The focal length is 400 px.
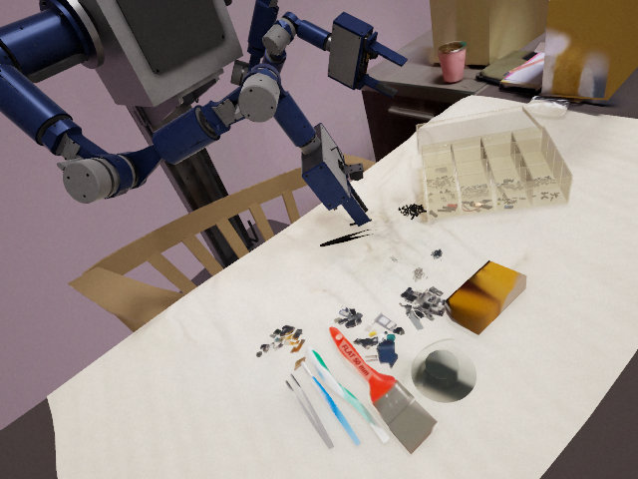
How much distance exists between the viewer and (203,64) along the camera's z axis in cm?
92.4

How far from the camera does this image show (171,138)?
0.620 metres

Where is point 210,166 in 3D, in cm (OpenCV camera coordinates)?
(-34.9, -23.6, 129.8)

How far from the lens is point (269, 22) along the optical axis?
111.8 cm

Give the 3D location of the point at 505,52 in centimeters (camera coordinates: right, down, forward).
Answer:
(55.9, -55.9, 120.2)

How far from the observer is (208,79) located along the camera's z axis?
957 millimetres

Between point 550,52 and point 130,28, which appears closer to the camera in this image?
point 130,28

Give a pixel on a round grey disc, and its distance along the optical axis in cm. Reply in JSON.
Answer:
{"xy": [452, 381], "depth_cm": 50.2}

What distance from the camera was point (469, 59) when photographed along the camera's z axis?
3.983 ft

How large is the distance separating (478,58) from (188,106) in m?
0.859

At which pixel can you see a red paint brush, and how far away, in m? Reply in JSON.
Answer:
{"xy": [414, 422], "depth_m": 0.474}

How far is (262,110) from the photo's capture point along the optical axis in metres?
0.562

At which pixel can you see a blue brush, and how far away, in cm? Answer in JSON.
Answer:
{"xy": [345, 424], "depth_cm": 49.7}

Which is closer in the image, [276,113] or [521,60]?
[276,113]

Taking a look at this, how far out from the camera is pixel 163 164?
119.7cm

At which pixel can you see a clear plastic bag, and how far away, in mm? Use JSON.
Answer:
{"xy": [554, 109], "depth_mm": 895}

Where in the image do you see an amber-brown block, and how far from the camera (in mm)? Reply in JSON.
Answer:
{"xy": [474, 302], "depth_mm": 558}

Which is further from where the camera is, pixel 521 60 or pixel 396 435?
pixel 521 60

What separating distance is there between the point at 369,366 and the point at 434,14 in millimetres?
1120

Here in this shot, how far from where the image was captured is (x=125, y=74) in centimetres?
84.4

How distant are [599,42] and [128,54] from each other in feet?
3.120

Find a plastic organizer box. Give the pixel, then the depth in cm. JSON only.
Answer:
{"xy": [530, 168], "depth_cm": 70.2}

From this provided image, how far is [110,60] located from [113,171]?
37.6 cm
